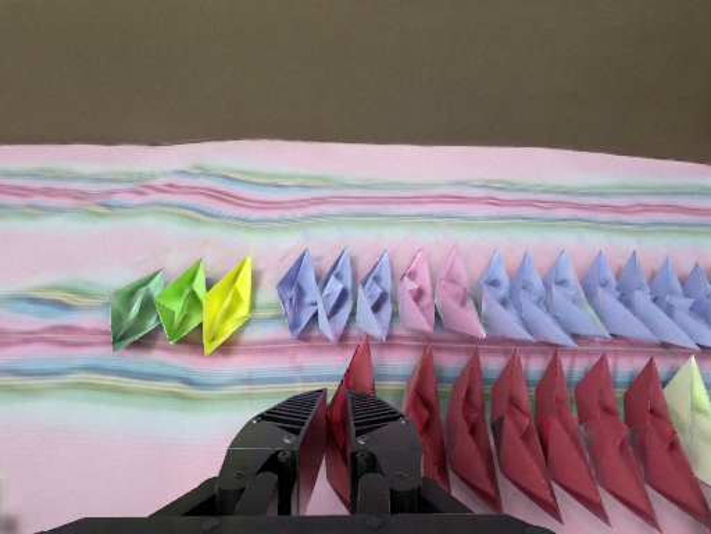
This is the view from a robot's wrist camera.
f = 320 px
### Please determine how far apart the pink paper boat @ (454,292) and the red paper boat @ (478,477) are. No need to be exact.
It's about 0.12 m.

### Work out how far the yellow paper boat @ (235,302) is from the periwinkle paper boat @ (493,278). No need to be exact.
About 0.21 m.

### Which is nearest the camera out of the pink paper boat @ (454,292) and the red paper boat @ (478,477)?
The red paper boat is nearer the lens.

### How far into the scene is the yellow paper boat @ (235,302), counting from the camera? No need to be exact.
The camera is 0.26 m from the yellow paper boat @ (235,302).

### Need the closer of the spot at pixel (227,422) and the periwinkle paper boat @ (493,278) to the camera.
The spot at pixel (227,422) is closer.

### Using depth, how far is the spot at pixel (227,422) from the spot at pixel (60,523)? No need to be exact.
I get 0.09 m.

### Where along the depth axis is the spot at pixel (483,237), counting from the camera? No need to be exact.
Its depth is about 0.30 m.

